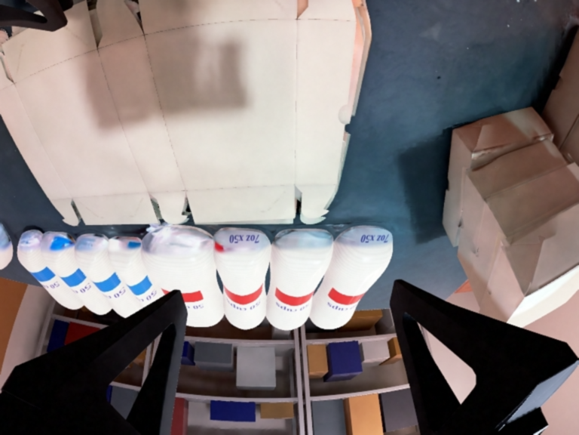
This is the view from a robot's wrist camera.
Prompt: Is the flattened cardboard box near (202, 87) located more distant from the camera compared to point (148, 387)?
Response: Yes.

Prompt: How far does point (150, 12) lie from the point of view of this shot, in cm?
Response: Depth: 18 cm.

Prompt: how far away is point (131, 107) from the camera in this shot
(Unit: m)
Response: 0.24 m.

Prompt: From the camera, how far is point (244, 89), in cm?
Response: Its depth is about 24 cm.

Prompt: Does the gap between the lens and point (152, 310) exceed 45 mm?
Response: Yes.

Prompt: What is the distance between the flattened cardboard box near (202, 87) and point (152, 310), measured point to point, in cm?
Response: Looks like 22 cm.

